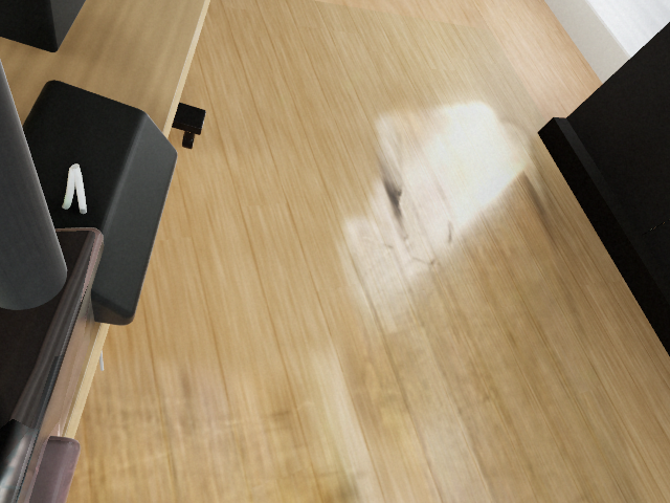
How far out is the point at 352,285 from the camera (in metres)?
1.218

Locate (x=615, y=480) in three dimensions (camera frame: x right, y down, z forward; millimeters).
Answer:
(755, 616, 1219)

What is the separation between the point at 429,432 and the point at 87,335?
1017 millimetres

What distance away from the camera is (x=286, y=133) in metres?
1.400

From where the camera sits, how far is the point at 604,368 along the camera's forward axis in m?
1.404

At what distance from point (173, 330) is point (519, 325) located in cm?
98.7

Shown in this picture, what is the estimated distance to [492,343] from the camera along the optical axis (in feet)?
4.247

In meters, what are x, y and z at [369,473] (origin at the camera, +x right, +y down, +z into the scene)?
(0.075, 0.489, 0.998)

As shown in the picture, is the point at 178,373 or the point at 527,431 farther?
the point at 527,431

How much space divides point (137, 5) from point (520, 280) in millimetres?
1359

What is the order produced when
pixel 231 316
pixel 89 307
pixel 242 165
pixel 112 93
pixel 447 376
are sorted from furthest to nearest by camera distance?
1. pixel 242 165
2. pixel 447 376
3. pixel 231 316
4. pixel 112 93
5. pixel 89 307

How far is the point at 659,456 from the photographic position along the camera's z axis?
4.309 ft

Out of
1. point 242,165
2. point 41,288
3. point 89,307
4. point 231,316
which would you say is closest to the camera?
point 41,288

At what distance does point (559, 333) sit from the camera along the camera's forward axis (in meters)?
1.406

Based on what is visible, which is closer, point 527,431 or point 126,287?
point 126,287

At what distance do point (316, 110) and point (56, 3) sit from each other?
124.3 cm

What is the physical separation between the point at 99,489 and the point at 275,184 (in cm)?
82.2

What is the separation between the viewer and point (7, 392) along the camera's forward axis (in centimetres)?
17.0

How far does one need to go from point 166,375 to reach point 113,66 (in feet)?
2.469

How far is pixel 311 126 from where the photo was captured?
1455 millimetres

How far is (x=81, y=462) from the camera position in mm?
824

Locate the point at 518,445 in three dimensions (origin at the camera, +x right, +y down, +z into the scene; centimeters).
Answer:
(47.4, 50.0, 116.5)
